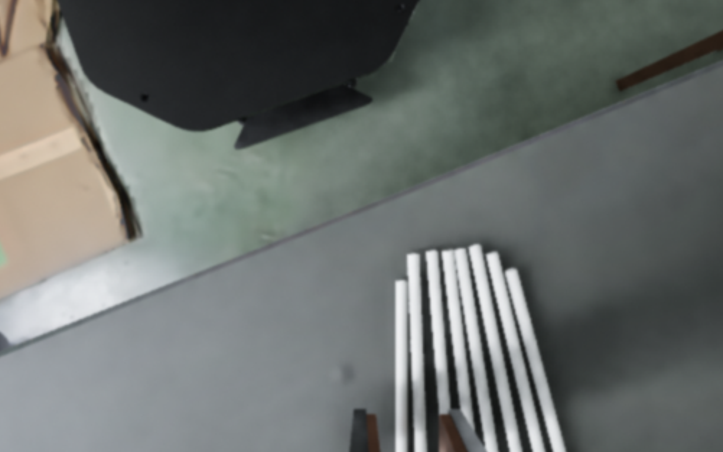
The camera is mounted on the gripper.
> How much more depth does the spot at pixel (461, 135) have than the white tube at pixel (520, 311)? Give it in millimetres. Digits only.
766
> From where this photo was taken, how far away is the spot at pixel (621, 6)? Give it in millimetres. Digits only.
892
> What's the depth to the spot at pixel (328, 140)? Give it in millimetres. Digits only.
889
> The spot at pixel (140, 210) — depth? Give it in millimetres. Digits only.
886
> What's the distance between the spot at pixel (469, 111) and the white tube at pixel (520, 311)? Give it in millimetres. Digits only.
835
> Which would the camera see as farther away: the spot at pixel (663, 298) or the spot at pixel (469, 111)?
spot at pixel (469, 111)
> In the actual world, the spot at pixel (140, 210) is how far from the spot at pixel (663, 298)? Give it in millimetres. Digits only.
954
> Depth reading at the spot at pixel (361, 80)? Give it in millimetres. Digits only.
885
